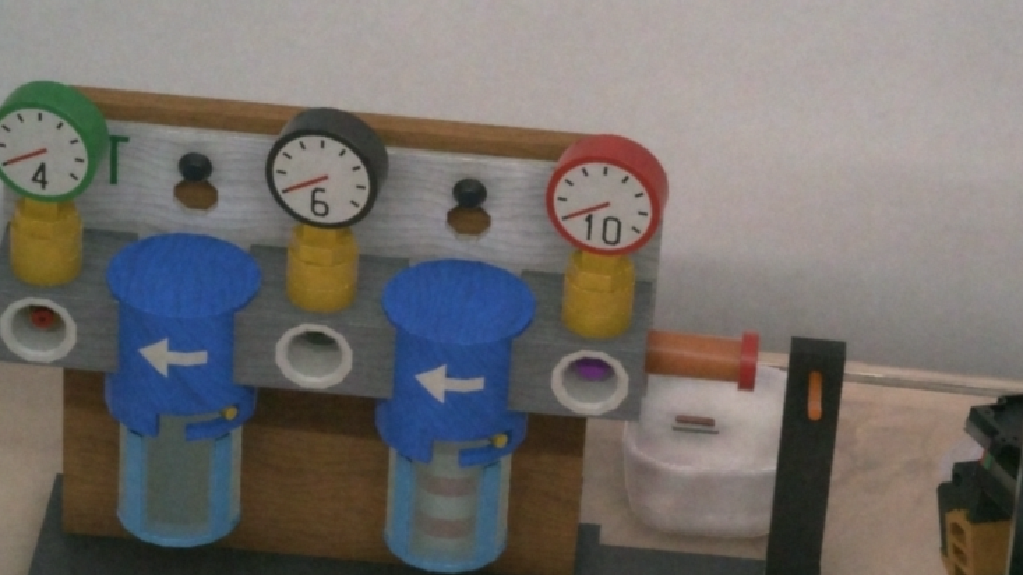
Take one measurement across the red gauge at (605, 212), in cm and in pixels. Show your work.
Actual span ≈ 4.8 cm
Edges: (547, 187), (653, 234)
Apparent span = sqrt((653 - 547)^2 + (234 - 187)^2) = 116 px
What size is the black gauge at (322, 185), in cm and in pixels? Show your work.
Actual span ≈ 4.8 cm
Edges: (266, 160), (372, 207)
Apparent span = sqrt((372 - 266)^2 + (207 - 160)^2) = 116 px
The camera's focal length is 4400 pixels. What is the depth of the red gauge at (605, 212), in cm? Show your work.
Distance from the camera = focal length * actual span / apparent span = 4400 * 4.8 / 116 = 182.1 cm
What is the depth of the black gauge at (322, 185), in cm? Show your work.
Distance from the camera = focal length * actual span / apparent span = 4400 * 4.8 / 116 = 182.1 cm
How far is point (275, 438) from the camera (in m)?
1.939
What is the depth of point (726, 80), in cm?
212.9
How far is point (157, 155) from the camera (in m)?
1.854
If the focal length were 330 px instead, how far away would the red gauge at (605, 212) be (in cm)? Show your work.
Distance from the camera = focal length * actual span / apparent span = 330 * 4.8 / 116 = 13.7 cm
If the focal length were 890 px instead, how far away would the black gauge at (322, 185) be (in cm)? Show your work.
Distance from the camera = focal length * actual span / apparent span = 890 * 4.8 / 116 = 36.8 cm
